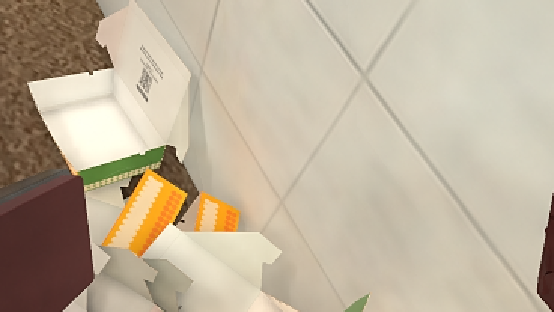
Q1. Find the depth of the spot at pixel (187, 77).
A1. 21.6 inches

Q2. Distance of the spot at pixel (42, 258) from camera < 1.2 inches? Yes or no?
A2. No

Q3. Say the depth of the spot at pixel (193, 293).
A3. 17.7 inches

